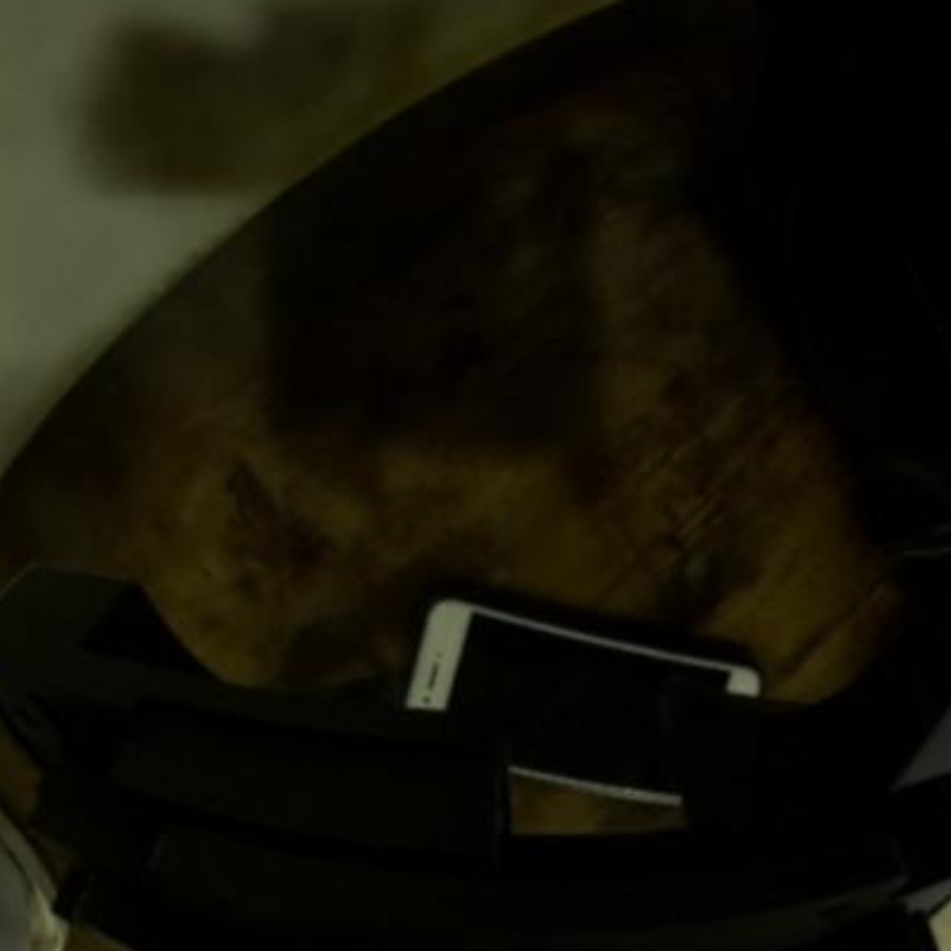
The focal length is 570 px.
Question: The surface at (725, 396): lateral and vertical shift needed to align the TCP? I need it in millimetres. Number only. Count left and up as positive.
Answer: -77, +49

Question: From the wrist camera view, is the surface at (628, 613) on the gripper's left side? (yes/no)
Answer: No.

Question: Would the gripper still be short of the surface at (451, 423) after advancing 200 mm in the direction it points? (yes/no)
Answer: No.

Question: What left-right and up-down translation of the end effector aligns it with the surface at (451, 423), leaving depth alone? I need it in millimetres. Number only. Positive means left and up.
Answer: +31, +41

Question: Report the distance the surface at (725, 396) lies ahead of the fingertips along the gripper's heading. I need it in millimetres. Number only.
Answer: 101

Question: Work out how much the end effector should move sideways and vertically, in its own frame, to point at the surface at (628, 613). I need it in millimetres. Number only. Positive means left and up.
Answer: -37, -25

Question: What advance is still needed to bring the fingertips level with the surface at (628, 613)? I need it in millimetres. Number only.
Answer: 58

